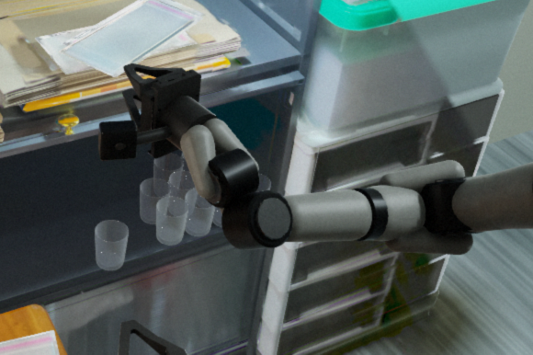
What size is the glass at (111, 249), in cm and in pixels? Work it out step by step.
True size ≈ 7.6 cm
Opposite edges: (111, 220), (111, 270)
Size in the image = 270 − 220 = 50 px
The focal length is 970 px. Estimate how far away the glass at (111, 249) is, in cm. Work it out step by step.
Distance = focal length × true size ÷ size in the image = 970 × 7.6 ÷ 50 = 147.4 cm
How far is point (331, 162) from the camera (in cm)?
156.8
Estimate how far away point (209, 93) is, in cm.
139.4
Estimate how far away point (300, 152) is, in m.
1.546
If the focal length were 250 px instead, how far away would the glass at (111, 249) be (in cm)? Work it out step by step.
Distance = focal length × true size ÷ size in the image = 250 × 7.6 ÷ 50 = 38.0 cm
